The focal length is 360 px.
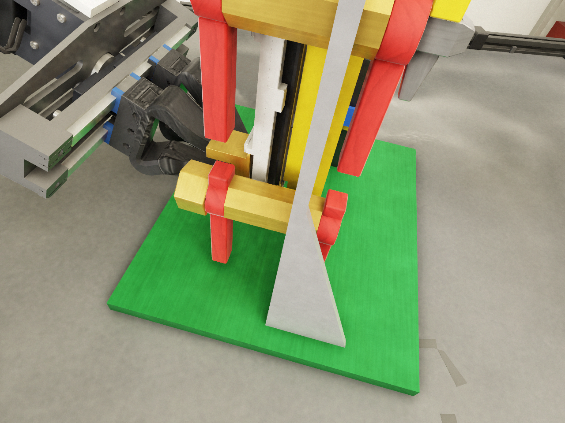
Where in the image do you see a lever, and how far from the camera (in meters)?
(388, 58), 0.096 meters

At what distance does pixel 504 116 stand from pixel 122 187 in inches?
14.97

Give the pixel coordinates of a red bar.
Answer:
(220,118)

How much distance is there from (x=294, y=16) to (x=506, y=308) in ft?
0.745

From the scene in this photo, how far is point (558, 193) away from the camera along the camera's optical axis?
309 mm

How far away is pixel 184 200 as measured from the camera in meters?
0.158

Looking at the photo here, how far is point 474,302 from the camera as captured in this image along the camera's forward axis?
0.229 m

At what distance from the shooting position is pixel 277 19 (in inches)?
3.64

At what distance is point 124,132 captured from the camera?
0.186 metres

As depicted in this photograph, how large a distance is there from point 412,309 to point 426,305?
0.019 metres

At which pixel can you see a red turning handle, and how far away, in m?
[338, 200], 0.150 m

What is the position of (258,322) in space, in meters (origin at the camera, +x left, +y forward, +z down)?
(0.013, 0.194, 0.061)

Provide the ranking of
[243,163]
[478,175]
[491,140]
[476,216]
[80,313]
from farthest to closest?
1. [491,140]
2. [478,175]
3. [476,216]
4. [80,313]
5. [243,163]

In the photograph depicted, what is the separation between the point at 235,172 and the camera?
0.175m

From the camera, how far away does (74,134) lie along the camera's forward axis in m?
0.150

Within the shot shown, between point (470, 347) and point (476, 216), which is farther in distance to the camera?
point (476, 216)

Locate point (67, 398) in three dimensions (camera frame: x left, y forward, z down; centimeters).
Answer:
(10.1, 16.8, 8.9)

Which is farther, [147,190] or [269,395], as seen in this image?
[147,190]

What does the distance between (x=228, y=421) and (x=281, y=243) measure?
0.336ft

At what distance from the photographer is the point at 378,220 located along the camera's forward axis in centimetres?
25.2
